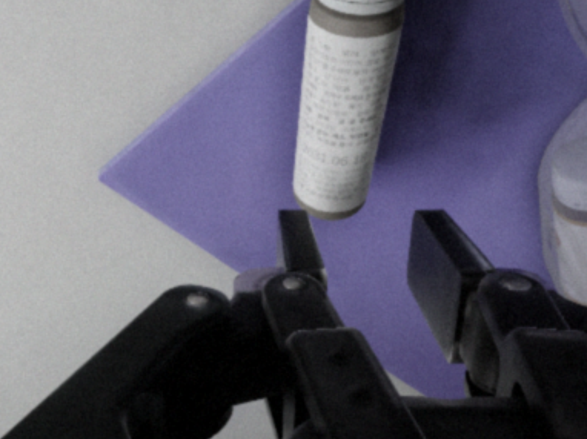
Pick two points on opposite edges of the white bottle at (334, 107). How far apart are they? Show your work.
True size ≈ 2.1 cm
Endpoints: (299, 104), (383, 112)
Size in pixels = √((383 − 299)² + (112 − 104)²) = 84 px
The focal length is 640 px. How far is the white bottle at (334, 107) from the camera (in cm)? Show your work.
Distance = focal length × true size ÷ size in pixels = 640 × 2.1 ÷ 84 = 16.0 cm
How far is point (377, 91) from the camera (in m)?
0.155
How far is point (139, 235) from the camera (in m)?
0.213
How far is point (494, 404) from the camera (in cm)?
9.5
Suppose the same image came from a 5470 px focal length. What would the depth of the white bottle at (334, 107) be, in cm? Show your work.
Distance = focal length × true size ÷ size in pixels = 5470 × 2.1 ÷ 84 = 136.8 cm
